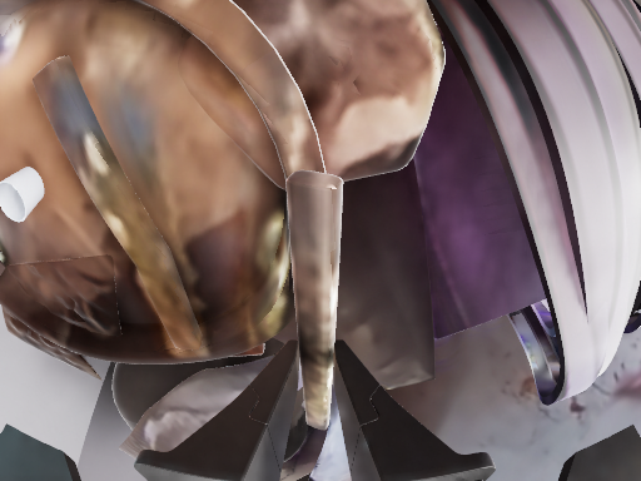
Tell me the distance from the viewpoint to point (x=572, y=196). Answer in a sentence.
The range from the camera to point (x=572, y=196) is 10.2 centimetres.
Could you estimate how far the small white hollow cylinder at (x=21, y=203) is from the camera? Answer in a sentence.
The photo places the small white hollow cylinder at (x=21, y=203) at a depth of 10.9 centimetres.
From this vantage point, how far off is point (x=394, y=207)? Answer in a sentence.
Looking through the camera, point (x=394, y=207) is about 18.6 centimetres away.
Let me know the depth of point (x=318, y=227). Answer in a sentence.
Point (x=318, y=227) appears at a camera distance of 8.3 centimetres.
